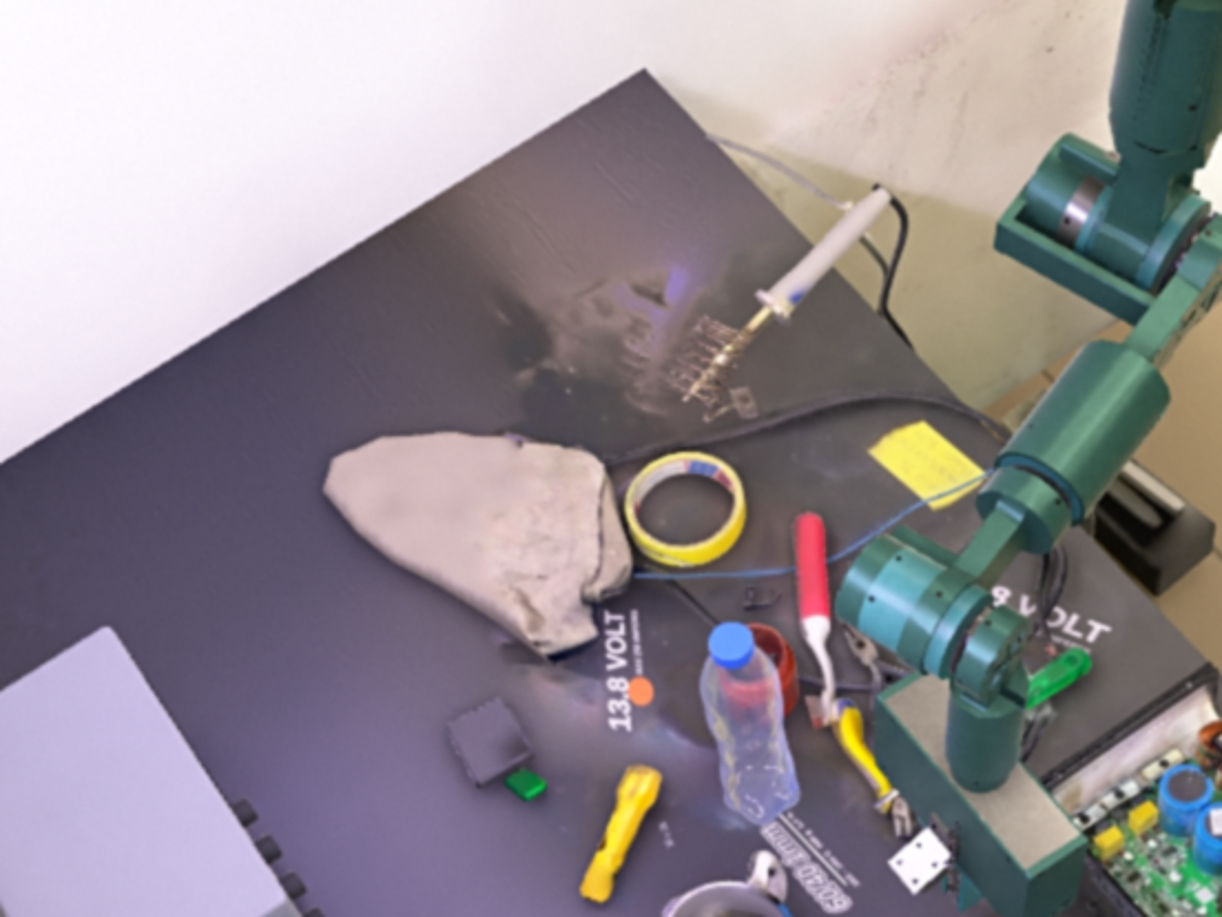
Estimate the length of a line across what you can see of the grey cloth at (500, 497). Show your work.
Real size ≈ 13.6 cm
Opposite edges: (442, 588), (536, 443)
Size in pixels = √((536 − 442)² + (588 − 443)²) = 173 px
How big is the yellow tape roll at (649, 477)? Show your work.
Real size ≈ 8.8 cm
Opposite edges: (626, 521), (743, 497)
Size in pixels = √((743 − 626)² + (521 − 497)²) = 119 px
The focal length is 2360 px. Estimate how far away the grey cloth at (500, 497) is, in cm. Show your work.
Distance from the camera = focal length × real size / size in pixels = 2360 × 13.6 / 173 = 185.5 cm
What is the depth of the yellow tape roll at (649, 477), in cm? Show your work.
Distance from the camera = focal length × real size / size in pixels = 2360 × 8.8 / 119 = 174.5 cm
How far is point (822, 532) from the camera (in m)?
1.73
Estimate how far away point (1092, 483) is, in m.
1.29
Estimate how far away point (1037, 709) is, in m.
1.66
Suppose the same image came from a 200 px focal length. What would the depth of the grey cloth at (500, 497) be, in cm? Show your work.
Distance from the camera = focal length × real size / size in pixels = 200 × 13.6 / 173 = 15.7 cm
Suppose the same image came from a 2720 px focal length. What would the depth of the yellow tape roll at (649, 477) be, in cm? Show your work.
Distance from the camera = focal length × real size / size in pixels = 2720 × 8.8 / 119 = 201.1 cm
